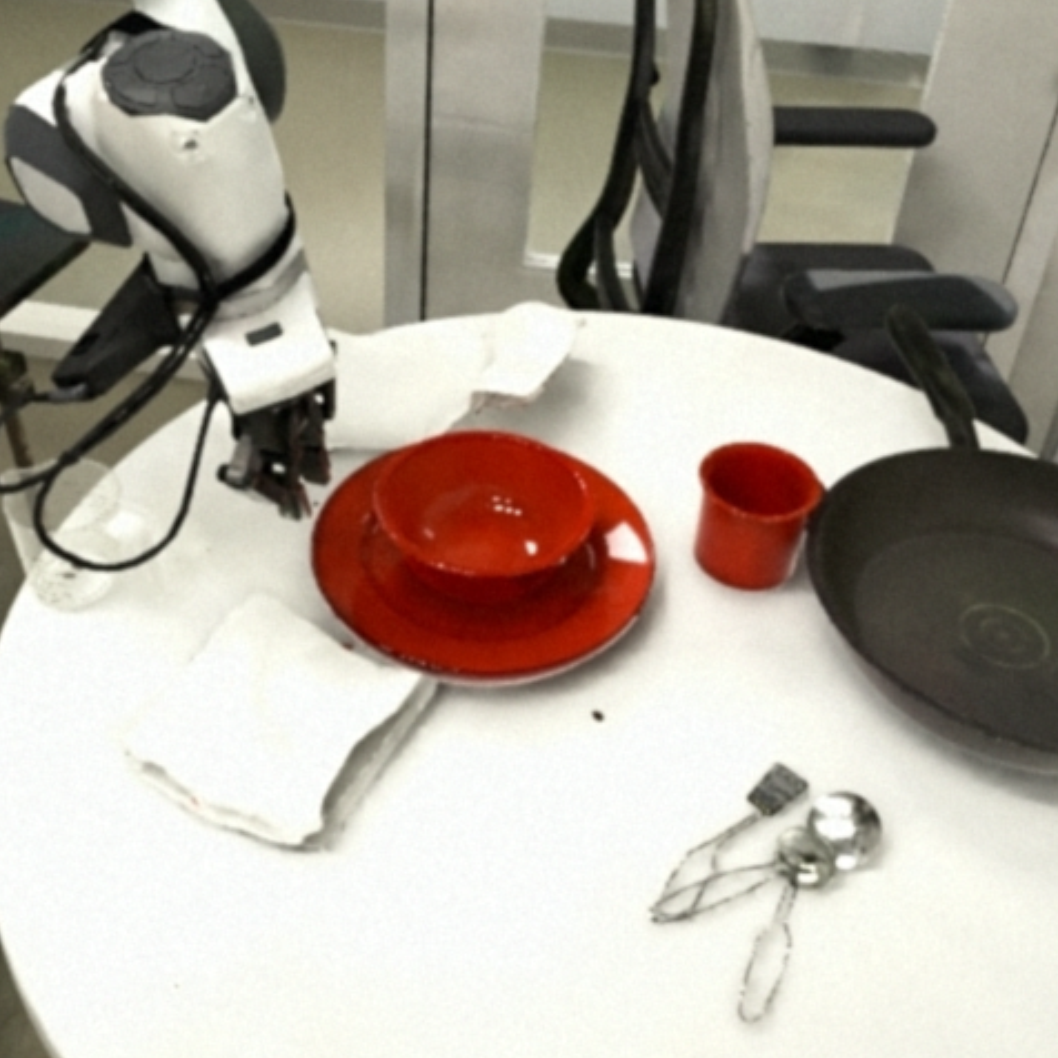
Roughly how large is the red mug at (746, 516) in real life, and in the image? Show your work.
True size: about 11.5 cm
Opposite edges: (720, 582), (775, 446)
Size in the image = sqrt((775 - 720)^2 + (582 - 446)^2) = 147 px
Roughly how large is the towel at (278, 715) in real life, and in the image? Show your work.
True size: about 14.8 cm
Opposite edges: (206, 819), (333, 637)
Size in the image = sqrt((333 - 206)^2 + (819 - 637)^2) = 222 px
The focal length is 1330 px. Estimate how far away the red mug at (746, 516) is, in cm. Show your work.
Depth = focal length * true size / size in the image = 1330 * 11.5 / 147 = 104.0 cm
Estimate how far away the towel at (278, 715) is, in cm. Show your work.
Depth = focal length * true size / size in the image = 1330 * 14.8 / 222 = 88.7 cm
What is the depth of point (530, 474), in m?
1.050
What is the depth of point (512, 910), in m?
0.796
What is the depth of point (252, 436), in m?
0.827
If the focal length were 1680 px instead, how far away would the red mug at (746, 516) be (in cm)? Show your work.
Depth = focal length * true size / size in the image = 1680 * 11.5 / 147 = 131.4 cm
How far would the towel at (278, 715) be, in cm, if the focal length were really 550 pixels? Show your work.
Depth = focal length * true size / size in the image = 550 * 14.8 / 222 = 36.7 cm
